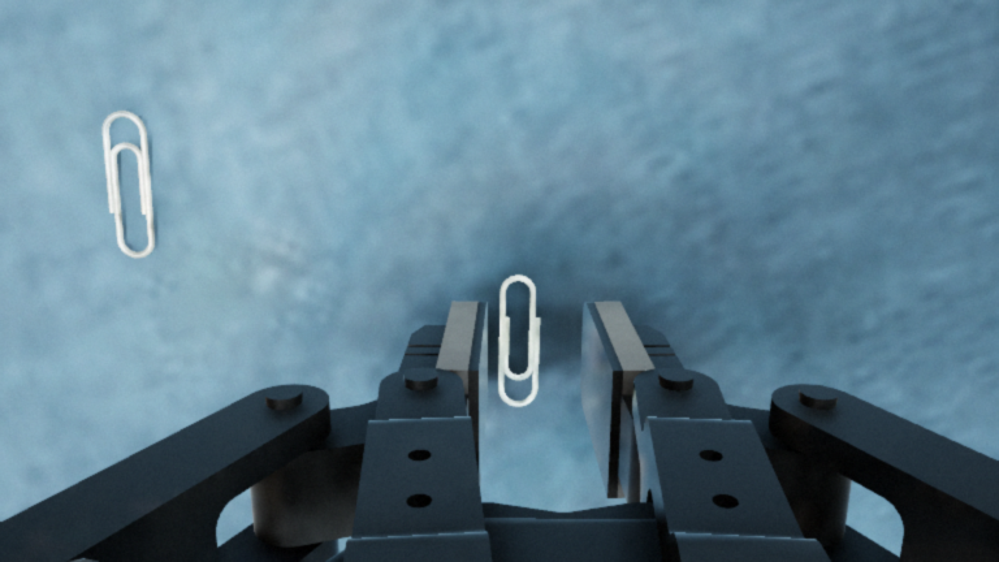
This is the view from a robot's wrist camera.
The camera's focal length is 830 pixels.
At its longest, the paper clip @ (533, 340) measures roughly 0.03 m.
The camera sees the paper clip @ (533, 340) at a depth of 0.17 m.
